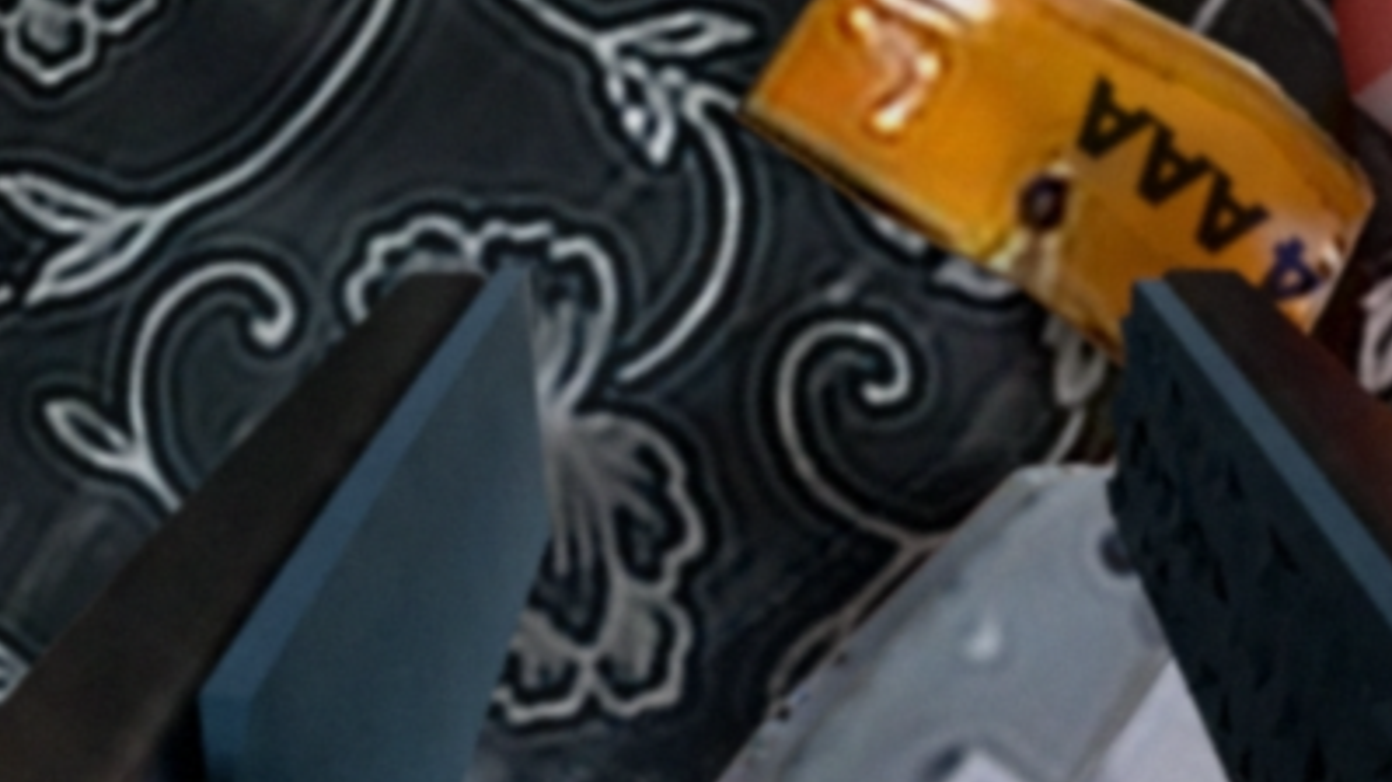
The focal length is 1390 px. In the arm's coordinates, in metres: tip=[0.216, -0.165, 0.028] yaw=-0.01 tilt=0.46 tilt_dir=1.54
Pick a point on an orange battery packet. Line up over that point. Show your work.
Orange battery packet: at (954, 141)
Going straight down, the gripper lands at: (808, 461)
Error right in the picture ≈ 0.020 m
Error up in the picture ≈ 0.042 m
Picture right, in the arm's axes = (cos(yaw), sin(yaw)) = (cos(-0.01), sin(-0.01)) = (1.000, -0.010)
Picture up, in the arm's axes = (-sin(yaw), cos(yaw)) = (0.010, 1.000)
Move = error right × picture right + error up × picture up = 0.020 × (1.000, -0.010) + 0.042 × (0.010, 1.000) = (0.020, 0.042) m
Target = tip + move = (0.216, -0.165) + (0.020, 0.042) = (0.236, -0.123) m
Distance to move = √(0.020² + 0.042²) = 0.047 m
Already lined up (within 0.02 m)? 0.047 ≥ 0.02, so no
